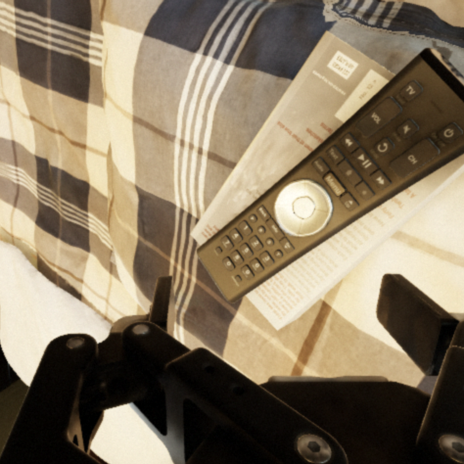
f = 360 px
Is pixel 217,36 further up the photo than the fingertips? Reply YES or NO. YES.
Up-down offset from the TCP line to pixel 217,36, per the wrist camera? You need 13 cm up.
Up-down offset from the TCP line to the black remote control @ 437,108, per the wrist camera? You need 7 cm up.
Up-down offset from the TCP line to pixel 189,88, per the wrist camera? You need 9 cm up.
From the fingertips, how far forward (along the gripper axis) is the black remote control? I'd say 3 cm.
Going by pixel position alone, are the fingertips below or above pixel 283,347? The fingertips appear above pixel 283,347 in the frame.
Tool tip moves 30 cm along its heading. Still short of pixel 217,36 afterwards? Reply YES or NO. NO
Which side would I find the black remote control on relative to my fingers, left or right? Right, as far as I can tell.
